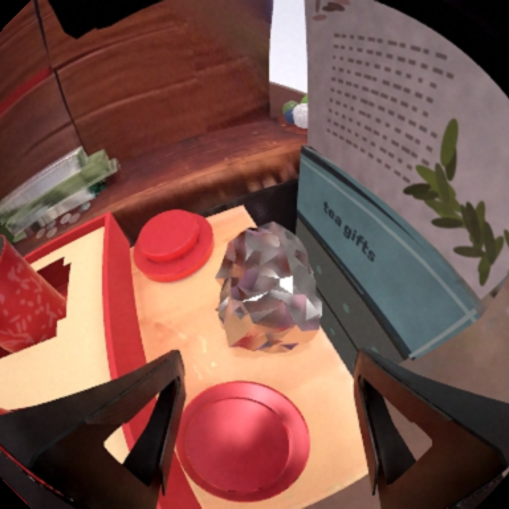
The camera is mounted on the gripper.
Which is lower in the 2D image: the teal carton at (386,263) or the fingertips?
The fingertips.

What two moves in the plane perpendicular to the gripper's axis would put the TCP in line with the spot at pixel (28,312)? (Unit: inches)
8.5 inches to the left, 0.8 inches down.

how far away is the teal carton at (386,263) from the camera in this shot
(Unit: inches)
About 10.0 inches.

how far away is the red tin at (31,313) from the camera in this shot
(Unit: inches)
About 5.5 inches.

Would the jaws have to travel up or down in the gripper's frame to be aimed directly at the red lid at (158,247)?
Up.

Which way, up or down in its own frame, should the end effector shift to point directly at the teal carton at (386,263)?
Down.

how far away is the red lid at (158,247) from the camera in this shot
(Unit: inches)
About 8.6 inches.

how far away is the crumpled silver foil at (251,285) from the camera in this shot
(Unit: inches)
About 6.1 inches.

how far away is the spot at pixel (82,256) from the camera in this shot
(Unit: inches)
About 8.0 inches.

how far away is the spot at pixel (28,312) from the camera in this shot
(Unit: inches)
About 5.4 inches.

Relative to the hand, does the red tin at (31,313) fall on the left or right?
Left.

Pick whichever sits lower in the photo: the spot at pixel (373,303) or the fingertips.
The fingertips.

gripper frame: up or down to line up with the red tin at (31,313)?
Down.

